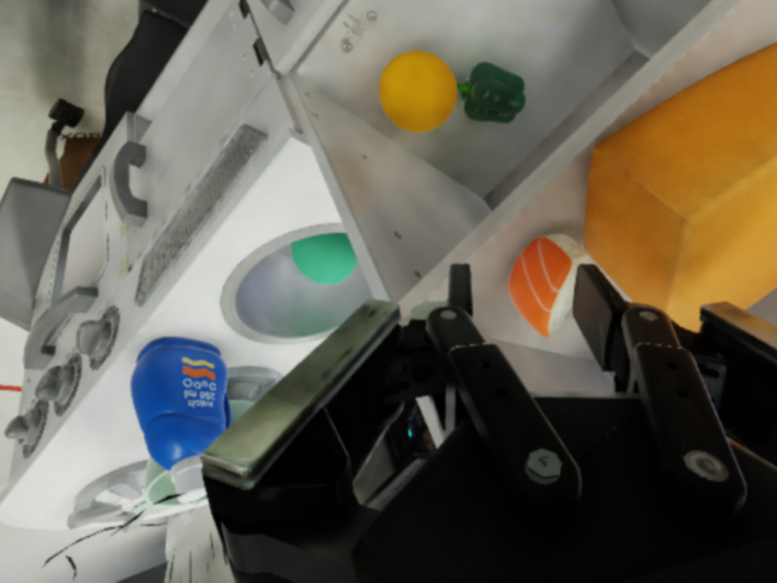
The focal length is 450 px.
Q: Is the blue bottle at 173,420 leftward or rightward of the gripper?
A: left
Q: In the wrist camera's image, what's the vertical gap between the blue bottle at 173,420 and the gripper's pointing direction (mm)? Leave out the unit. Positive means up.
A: -165
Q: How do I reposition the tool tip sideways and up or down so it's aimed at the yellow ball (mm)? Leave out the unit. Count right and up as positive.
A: [-46, +60]
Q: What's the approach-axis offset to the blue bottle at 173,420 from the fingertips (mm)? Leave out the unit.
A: 113
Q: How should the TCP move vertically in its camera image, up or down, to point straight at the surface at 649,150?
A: up
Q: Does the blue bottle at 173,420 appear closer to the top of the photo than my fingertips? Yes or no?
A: no
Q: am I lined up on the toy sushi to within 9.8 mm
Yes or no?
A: no
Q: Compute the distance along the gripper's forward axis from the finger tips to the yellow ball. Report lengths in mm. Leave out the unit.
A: 211
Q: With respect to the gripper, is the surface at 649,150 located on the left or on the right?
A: right
